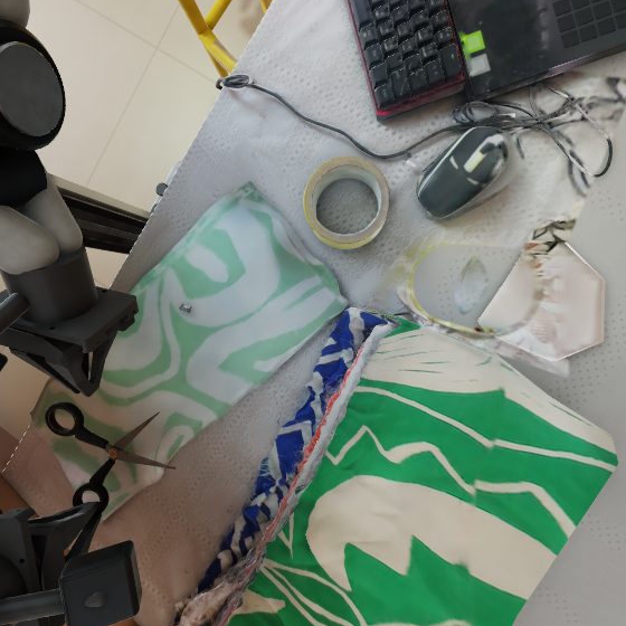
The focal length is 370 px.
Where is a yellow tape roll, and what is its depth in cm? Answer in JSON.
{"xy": [330, 171], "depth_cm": 44.6}
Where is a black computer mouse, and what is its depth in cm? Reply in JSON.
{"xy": [480, 164], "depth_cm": 42.3}
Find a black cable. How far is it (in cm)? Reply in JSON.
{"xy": [483, 122], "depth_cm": 44.3}
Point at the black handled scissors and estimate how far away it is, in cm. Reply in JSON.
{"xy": [105, 468], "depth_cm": 34.6}
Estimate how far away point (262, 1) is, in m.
0.571
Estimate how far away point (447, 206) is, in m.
0.440
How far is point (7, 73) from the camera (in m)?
0.197
